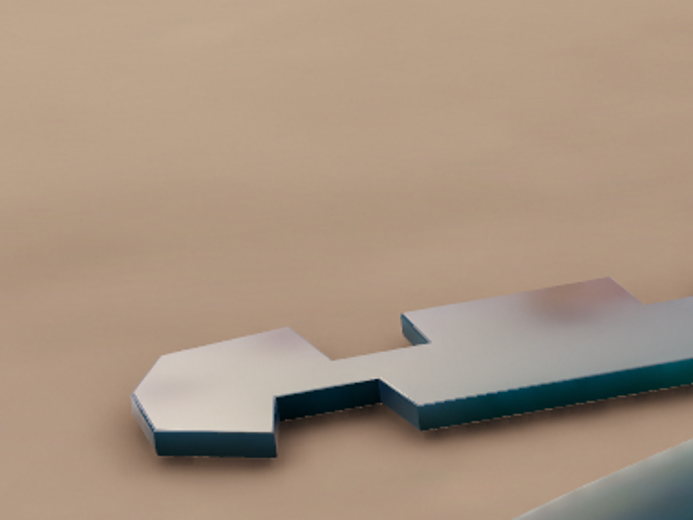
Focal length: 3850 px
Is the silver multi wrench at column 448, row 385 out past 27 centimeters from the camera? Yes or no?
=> yes
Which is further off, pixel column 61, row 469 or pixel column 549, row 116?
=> pixel column 549, row 116
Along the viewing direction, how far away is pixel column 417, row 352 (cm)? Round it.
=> 41 centimeters
